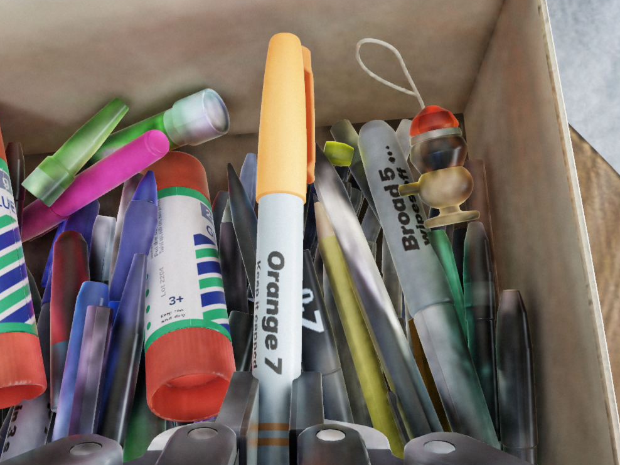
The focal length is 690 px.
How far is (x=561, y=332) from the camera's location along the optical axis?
0.175 m

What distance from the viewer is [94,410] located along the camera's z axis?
0.648 feet

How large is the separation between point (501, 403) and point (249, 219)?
0.092m

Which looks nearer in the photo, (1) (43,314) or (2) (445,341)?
(2) (445,341)

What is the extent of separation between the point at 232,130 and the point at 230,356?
4.27 inches

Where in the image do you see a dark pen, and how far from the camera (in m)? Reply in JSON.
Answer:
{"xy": [509, 329], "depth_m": 0.192}

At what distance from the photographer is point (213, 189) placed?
0.276 metres

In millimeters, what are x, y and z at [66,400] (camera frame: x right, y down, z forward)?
(-72, 50, 203)

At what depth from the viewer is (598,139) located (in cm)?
77.7

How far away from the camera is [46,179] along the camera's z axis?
0.231 meters

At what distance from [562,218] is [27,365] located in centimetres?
15.3

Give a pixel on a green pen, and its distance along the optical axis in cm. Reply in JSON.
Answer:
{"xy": [59, 169], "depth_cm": 23.2}

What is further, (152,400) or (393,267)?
(393,267)

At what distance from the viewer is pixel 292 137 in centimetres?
17.8

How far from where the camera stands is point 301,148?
17.9cm

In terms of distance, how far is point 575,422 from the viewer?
169mm

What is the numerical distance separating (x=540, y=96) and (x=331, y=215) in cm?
7.5

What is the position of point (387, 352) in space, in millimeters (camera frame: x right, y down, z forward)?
(23, 35, 202)

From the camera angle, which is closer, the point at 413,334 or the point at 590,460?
the point at 590,460
